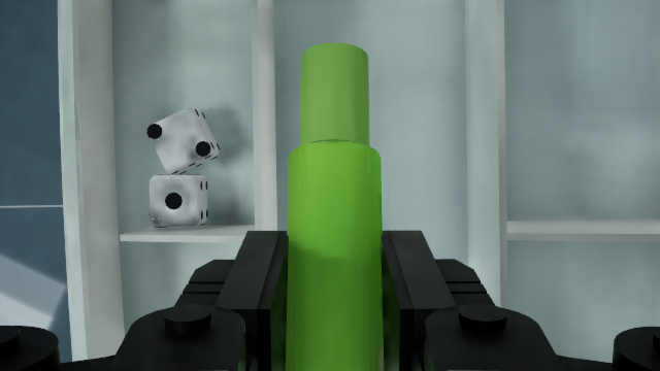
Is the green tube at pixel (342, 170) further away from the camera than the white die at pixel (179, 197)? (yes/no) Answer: No
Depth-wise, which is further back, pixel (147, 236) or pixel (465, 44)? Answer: Pixel (465, 44)
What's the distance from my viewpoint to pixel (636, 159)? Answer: 20.8 cm
